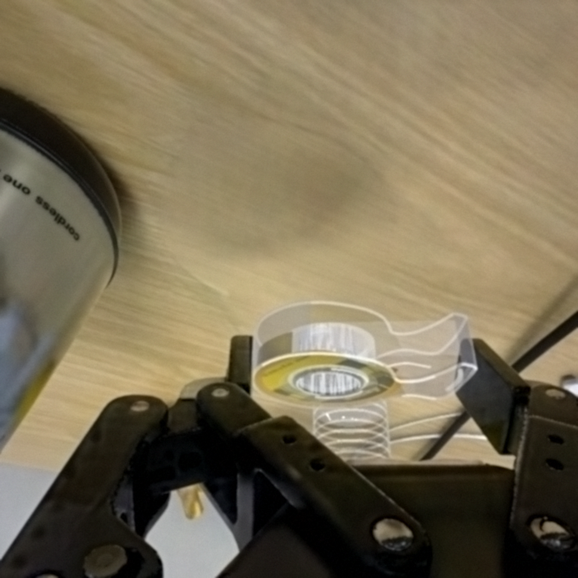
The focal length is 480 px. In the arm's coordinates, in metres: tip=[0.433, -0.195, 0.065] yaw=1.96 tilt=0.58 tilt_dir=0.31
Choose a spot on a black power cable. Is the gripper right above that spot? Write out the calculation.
Black power cable: at (546, 341)
Spot straight below the gripper: (341, 181)
Error right in the picture ≈ 0.148 m
Error up in the picture ≈ -0.105 m
Picture right, in the arm's axes = (cos(yaw), sin(yaw)) = (cos(1.96), sin(1.96)) = (-0.379, 0.925)
Picture up, in the arm's axes = (-sin(yaw), cos(yaw)) = (-0.925, -0.379)
Move = error right · picture right + error up · picture up = 0.148 · (-0.379, 0.925) + (-0.105) · (-0.925, -0.379) = (0.041, 0.177) m
Goal = tip + move = (0.433, -0.195) + (0.041, 0.177) = (0.474, -0.018) m
Length of the move = √(0.041² + 0.177²) = 0.182 m
Lined up (within 0.02 m)? 0.182 ≥ 0.02, so no
